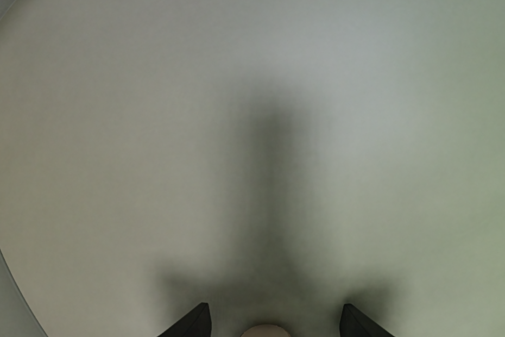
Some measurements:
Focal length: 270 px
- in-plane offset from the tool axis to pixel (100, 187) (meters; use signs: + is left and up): [0.076, 0.049]
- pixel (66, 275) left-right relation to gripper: left
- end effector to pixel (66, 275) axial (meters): 0.017
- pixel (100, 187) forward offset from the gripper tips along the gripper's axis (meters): 0.017
